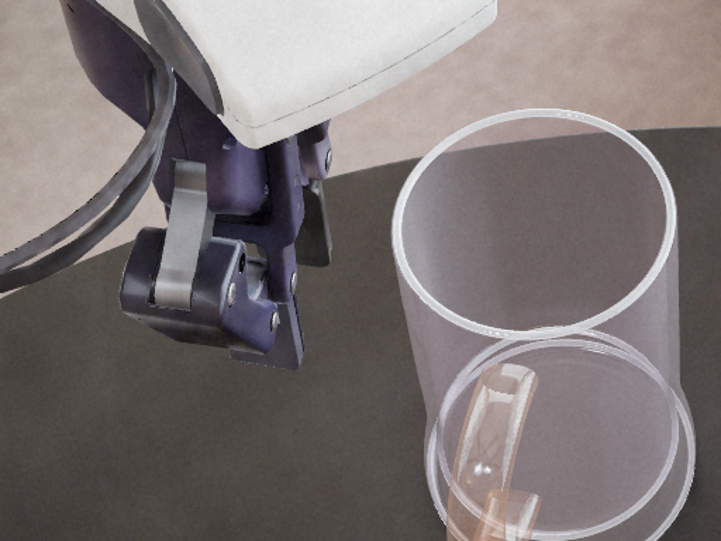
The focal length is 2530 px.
In the comparison between the point at 587,76 and the clear cup near 558,203, the closer to the camera is the clear cup near 558,203.
Between the point at 552,89 and the point at 386,328, the more distant from the lens is the point at 552,89.
In camera coordinates, the point at 447,16 has a depth of 20.8 inches.
Comparing the point at 45,48 and the point at 226,92, the smaller distance from the camera belongs to the point at 226,92.
The camera is separated from the point at 302,403 by 36.6 inches.
The actual distance between the clear cup near 558,203 and the point at 552,89 is close to 43.1 inches.
